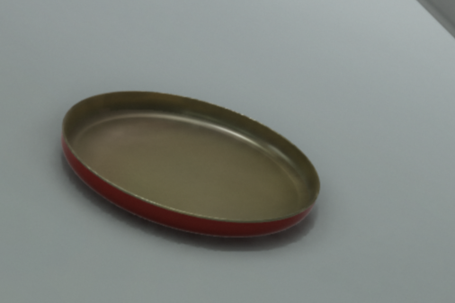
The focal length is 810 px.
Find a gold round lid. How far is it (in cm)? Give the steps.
Location: (189, 188)
Edge pixels: (61, 132), (317, 196)
Size in the image = sqrt((317 - 61)^2 + (196 - 132)^2) = 264 px
Actual size: about 6.7 cm
Distance from the camera = focal length * actual size / size in the image = 810 * 6.7 / 264 = 20.6 cm
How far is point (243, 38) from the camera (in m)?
0.318
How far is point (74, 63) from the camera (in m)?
0.245
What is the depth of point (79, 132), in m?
0.207
